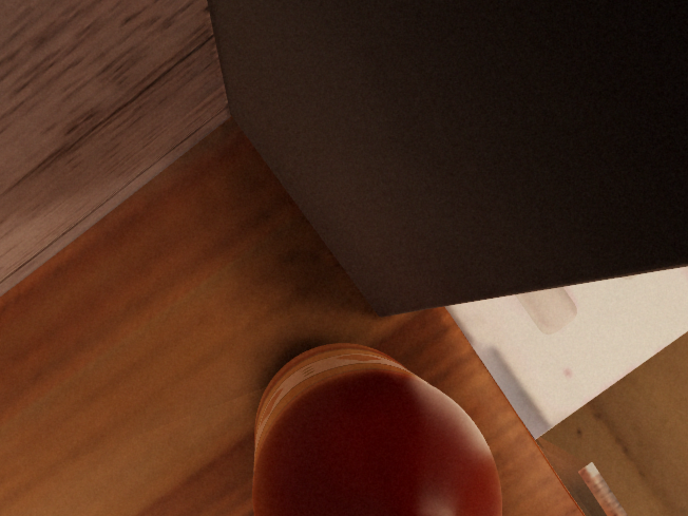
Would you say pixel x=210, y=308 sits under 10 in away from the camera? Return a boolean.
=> true
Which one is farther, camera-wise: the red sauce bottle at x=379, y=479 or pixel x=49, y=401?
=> pixel x=49, y=401
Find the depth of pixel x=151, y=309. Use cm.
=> 18.5 cm
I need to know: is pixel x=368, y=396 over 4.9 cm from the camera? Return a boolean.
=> true
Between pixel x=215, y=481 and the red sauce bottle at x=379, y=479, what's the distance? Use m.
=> 0.089 m
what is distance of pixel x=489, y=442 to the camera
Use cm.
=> 18.9 cm
